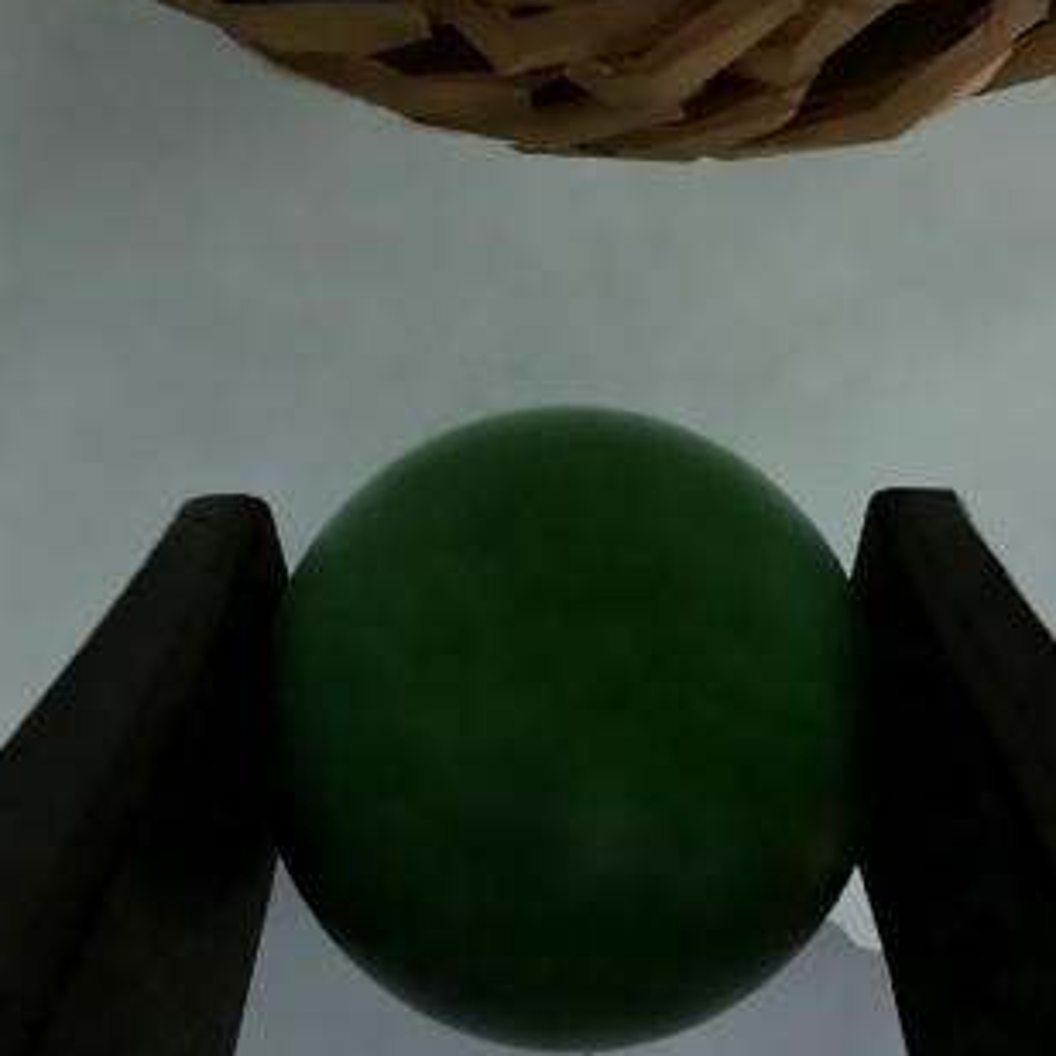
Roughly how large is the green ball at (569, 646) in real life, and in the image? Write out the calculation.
Physical size ≈ 3.9 cm
Edge pixels: (569, 405), (569, 1051)
Size in pixels = 1051 − 405 = 646 px
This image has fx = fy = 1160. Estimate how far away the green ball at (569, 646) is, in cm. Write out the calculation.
Depth = focal length × physical size / size in pixels = 1160 × 3.9 / 646 = 7.0 cm
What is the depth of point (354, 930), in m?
0.069
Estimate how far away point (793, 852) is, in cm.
6.7
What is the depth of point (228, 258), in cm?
16.0
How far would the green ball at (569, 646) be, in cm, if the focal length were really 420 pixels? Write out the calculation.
Depth = focal length × physical size / size in pixels = 420 × 3.9 / 646 = 2.5 cm
